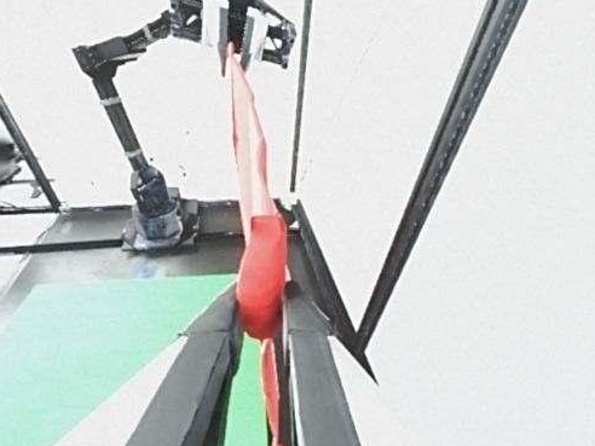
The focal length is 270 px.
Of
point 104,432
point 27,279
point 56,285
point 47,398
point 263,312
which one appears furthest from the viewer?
point 27,279

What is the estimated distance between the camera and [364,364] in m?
0.54

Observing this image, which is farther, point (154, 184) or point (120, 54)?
point (154, 184)

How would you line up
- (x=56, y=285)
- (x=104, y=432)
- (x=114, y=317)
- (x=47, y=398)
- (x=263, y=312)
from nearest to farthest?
(x=104, y=432) → (x=263, y=312) → (x=47, y=398) → (x=114, y=317) → (x=56, y=285)

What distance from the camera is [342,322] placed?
58.9 centimetres

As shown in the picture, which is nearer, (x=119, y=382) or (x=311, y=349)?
(x=311, y=349)

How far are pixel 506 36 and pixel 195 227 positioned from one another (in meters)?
0.75

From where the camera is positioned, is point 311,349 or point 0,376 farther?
point 0,376

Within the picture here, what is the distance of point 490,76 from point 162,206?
739 millimetres

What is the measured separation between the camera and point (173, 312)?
51.0 cm

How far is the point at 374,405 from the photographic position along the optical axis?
0.05 metres

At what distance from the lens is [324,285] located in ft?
2.19

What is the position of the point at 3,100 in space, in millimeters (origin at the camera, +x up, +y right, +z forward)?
(287, -714, 639)

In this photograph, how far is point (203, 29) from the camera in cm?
33.1

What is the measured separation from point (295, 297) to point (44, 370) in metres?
0.57

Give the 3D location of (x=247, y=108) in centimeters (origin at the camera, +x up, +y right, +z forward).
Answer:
(8.9, -4.2, 22.3)

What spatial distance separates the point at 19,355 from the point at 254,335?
0.59 meters

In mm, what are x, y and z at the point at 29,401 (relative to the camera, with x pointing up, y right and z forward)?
(-269, -401, 365)

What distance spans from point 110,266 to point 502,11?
83.8 cm

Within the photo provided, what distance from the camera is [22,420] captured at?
347 mm

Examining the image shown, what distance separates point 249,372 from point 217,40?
0.47m

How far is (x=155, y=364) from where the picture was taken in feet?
0.18

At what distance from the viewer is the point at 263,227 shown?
0.08 m
